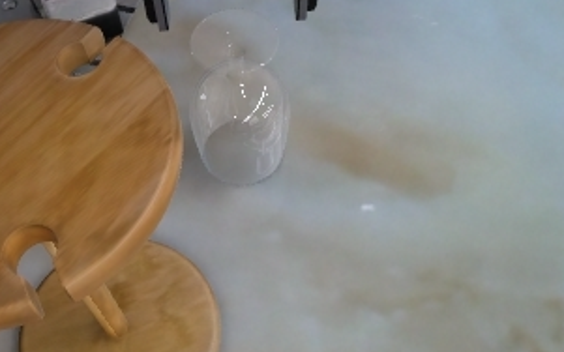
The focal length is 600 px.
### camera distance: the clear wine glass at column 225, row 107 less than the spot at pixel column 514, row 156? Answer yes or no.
Yes.

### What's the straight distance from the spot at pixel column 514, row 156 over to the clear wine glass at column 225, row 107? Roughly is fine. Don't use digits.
Twenty-six centimetres.

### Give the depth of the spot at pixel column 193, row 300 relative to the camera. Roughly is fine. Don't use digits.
Forty-six centimetres.

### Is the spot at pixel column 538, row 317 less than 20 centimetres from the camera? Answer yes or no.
No.

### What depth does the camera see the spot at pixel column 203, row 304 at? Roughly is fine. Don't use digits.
Forty-five centimetres.

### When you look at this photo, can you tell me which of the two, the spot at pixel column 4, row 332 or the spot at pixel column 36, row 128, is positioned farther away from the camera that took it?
The spot at pixel column 4, row 332.

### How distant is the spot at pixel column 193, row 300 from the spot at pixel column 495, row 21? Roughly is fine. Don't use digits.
Forty-two centimetres.

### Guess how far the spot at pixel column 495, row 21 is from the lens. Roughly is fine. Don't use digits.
Sixty-four centimetres.

